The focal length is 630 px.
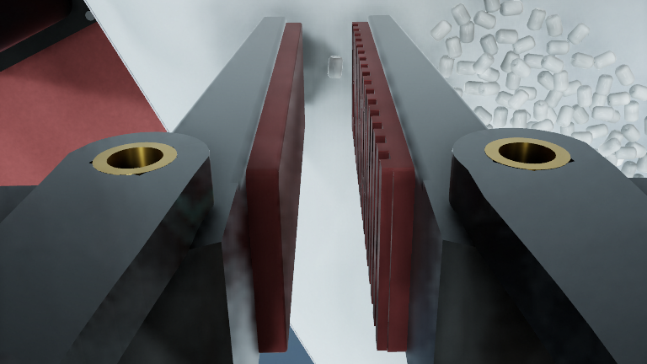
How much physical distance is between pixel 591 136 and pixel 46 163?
712 millimetres

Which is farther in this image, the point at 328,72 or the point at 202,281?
the point at 328,72

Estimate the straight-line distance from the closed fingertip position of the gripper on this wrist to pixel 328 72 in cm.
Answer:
1.0

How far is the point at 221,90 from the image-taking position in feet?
0.25

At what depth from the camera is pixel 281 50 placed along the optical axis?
100mm

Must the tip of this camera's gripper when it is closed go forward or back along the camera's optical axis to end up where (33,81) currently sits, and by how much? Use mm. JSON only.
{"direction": "forward", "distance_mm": 572}

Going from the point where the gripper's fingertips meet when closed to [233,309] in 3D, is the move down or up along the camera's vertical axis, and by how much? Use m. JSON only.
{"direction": "down", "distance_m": 0.030}

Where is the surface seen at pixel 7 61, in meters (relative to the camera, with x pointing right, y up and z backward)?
(-0.337, 0.128, -0.673)

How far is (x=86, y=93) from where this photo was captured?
0.70 meters

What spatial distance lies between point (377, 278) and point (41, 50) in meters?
0.70

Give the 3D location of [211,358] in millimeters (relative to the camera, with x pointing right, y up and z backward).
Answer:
(-8, -13, -48)

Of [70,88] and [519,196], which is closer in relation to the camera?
[519,196]

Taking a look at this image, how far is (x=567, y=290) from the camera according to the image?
0.100 feet

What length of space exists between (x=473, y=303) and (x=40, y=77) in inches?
28.86

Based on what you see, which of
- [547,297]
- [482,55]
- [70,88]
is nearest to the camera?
[547,297]

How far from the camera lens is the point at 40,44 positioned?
665mm

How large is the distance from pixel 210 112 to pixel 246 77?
0.047 feet

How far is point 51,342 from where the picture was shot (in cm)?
2.8

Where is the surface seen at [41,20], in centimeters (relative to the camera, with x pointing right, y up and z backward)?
(-25.8, 14.8, -57.9)

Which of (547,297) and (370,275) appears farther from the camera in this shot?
(370,275)

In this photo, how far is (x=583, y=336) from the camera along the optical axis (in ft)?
0.09

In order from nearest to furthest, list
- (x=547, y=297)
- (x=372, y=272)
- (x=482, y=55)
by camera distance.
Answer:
(x=547, y=297) → (x=372, y=272) → (x=482, y=55)

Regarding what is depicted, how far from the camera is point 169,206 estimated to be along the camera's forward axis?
3.9 centimetres

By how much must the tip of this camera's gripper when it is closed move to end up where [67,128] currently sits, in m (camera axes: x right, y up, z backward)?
(-0.292, 0.041, -0.595)

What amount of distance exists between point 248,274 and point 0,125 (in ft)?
2.47

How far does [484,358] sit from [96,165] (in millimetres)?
32

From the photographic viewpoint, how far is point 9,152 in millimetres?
731
